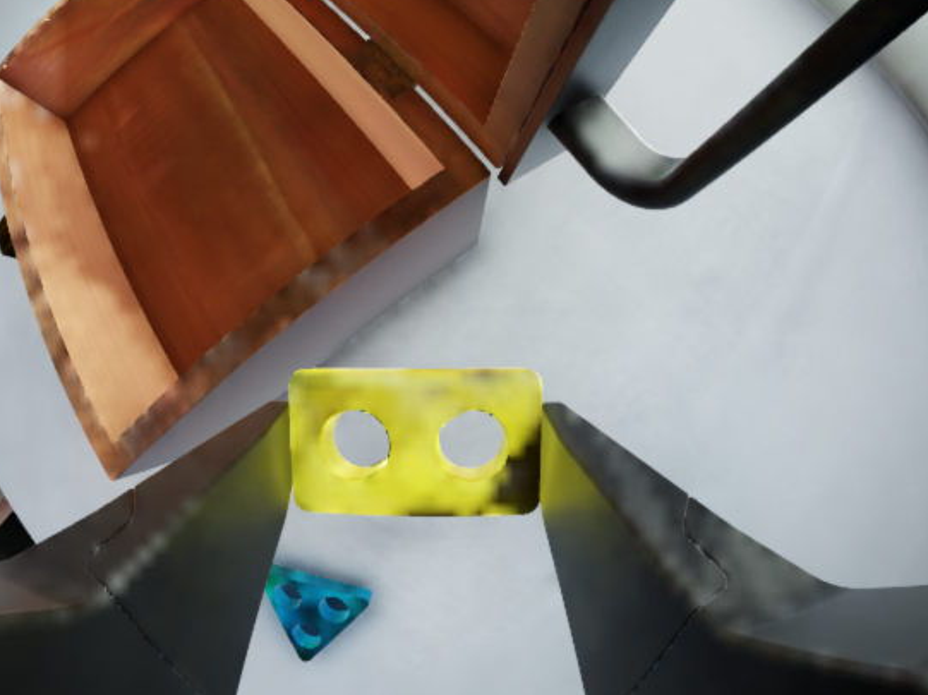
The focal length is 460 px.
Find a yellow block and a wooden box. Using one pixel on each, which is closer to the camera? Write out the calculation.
Yellow block: at (518, 409), depth ~ 7.7 cm
Wooden box: at (153, 191), depth ~ 17.3 cm
Depths: 7.7 < 17.3
Closer: yellow block
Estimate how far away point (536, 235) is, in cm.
17.4
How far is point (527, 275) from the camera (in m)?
0.174
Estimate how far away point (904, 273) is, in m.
0.167
